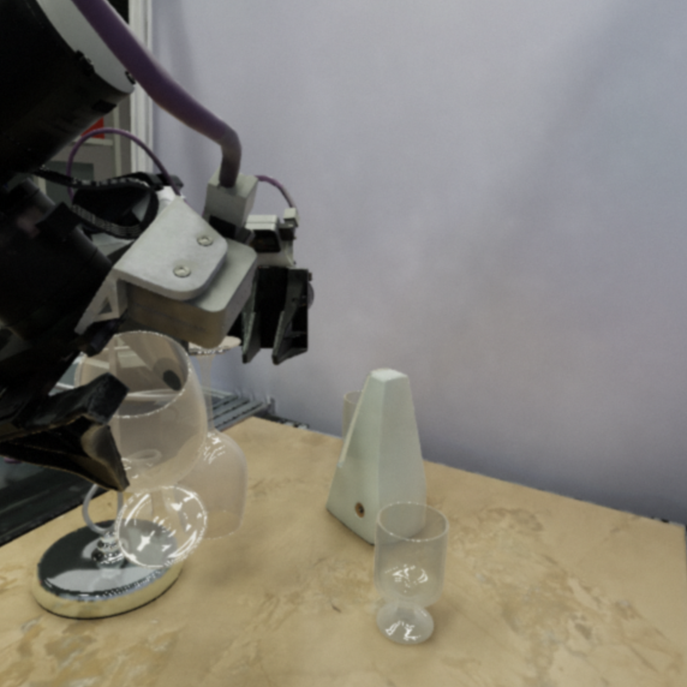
Input: Checking: how far is the clear wine glass at (401, 571) from my camera right now? Give it in centimeters. A rough figure will do. Write numbers in words.
Output: fifty-three centimetres
Input: Is the spot at (610, 78) set back farther from the camera than the spot at (649, 661)?
Output: yes
Input: What depth does the camera see the spot at (639, 555) at? Give it in centimeters. A rough figure will do. Write numbers in words.
Output: seventy-one centimetres
